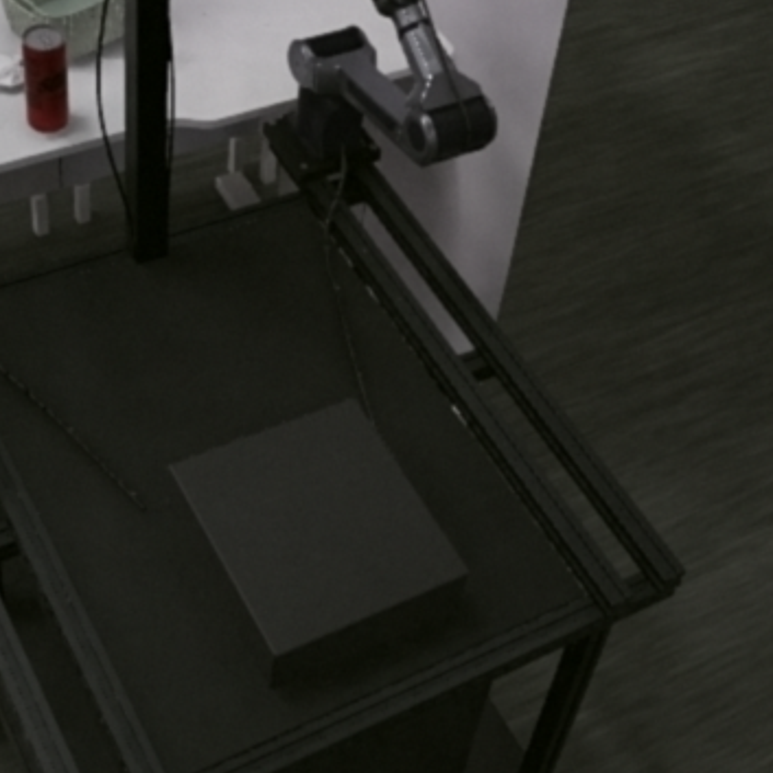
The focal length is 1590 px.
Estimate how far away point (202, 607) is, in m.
1.677
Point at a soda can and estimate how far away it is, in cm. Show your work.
Position in the image: (40, 86)
Edge pixels: (43, 24), (47, 133)
Apparent size = √((47 − 43)² + (133 − 24)²) = 109 px
True size ≈ 14.8 cm
Depth = focal length × true size ÷ apparent size = 1590 × 14.8 ÷ 109 = 215.9 cm
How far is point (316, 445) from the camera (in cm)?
175.6
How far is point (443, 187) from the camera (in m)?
2.539
